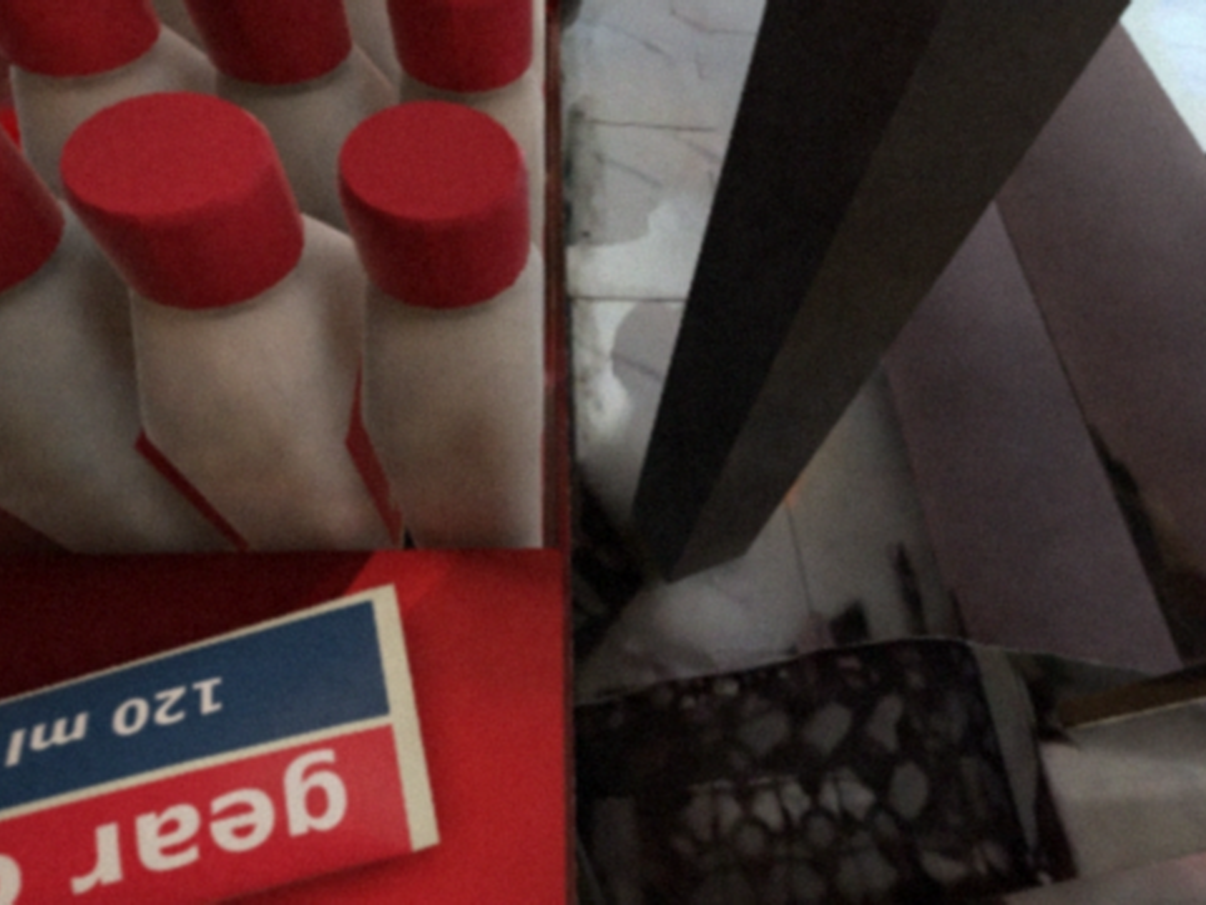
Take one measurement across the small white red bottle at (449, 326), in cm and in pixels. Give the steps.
Real size ≈ 3.5 cm
Edge pixels: (362, 337), (542, 316)
Apparent size = √((542 - 362)² + (337 - 316)²) = 181 px
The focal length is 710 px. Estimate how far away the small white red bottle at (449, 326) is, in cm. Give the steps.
Distance from the camera = focal length · real size / apparent size = 710 · 3.5 / 181 = 13.7 cm
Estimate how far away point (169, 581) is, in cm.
16.4
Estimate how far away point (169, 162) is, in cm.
10.7
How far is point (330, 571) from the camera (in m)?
0.169
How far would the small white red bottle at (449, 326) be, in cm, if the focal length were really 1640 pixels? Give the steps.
Distance from the camera = focal length · real size / apparent size = 1640 · 3.5 / 181 = 31.7 cm
